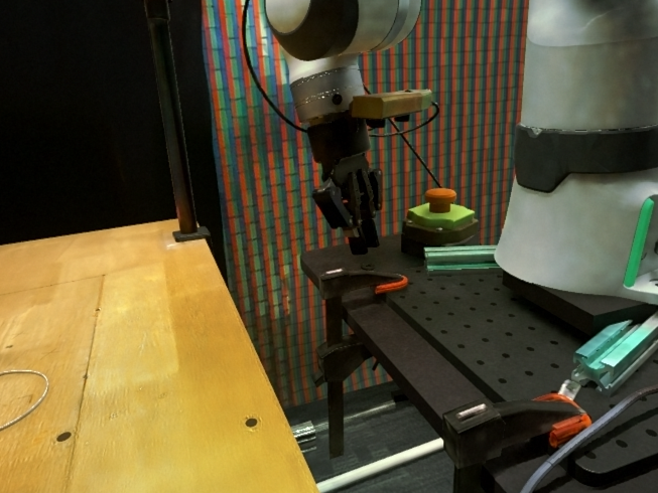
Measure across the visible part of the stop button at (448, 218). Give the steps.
Physical span ≈ 9.9 cm
Edges: (402, 231), (474, 212)
Span in pixels = √((474 − 402)² + (231 − 212)²) = 74 px
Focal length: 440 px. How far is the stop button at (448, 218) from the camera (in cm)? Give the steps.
Distance from the camera = focal length × physical span ÷ span in pixels = 440 × 9.9 ÷ 74 = 58.9 cm
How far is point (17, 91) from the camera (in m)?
0.765
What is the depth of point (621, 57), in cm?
33.6
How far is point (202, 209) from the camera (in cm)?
101.6
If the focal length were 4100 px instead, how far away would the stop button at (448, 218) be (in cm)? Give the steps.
Distance from the camera = focal length × physical span ÷ span in pixels = 4100 × 9.9 ÷ 74 = 548.5 cm
